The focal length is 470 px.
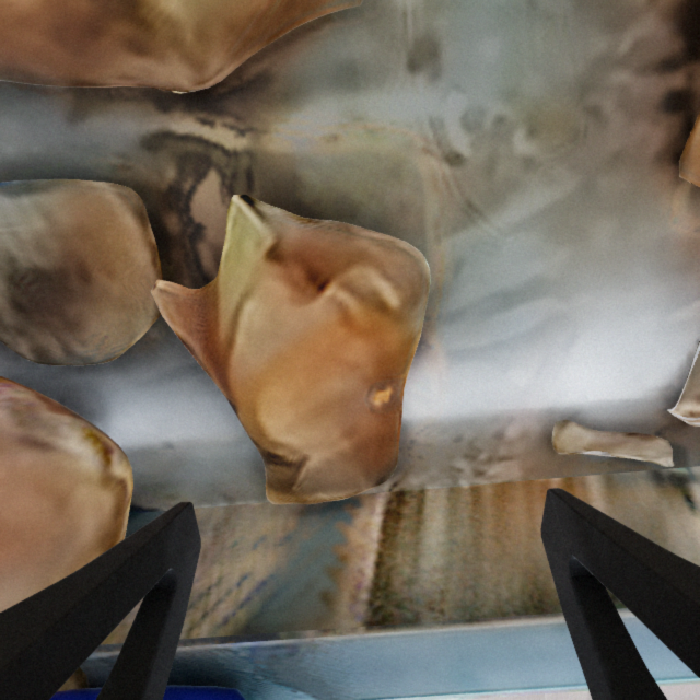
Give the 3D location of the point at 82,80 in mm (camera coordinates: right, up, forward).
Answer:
(-79, 79, 138)

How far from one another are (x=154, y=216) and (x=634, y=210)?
0.159 meters

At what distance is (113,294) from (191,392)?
4.9 centimetres

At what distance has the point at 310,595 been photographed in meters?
0.164

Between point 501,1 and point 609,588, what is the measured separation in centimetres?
14.7

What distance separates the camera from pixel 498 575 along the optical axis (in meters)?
0.163

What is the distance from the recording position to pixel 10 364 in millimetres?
181

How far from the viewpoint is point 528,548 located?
0.171m

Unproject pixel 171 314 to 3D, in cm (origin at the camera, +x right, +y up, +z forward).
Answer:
(-5.5, 1.1, 14.4)

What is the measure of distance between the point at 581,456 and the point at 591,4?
158 millimetres

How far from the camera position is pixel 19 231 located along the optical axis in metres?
0.148

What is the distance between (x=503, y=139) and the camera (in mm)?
146

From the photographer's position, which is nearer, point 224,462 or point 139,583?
point 139,583

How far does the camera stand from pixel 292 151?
0.486ft

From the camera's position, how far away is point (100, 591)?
0.075m

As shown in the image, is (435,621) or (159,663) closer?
(159,663)

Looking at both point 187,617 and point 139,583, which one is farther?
point 187,617
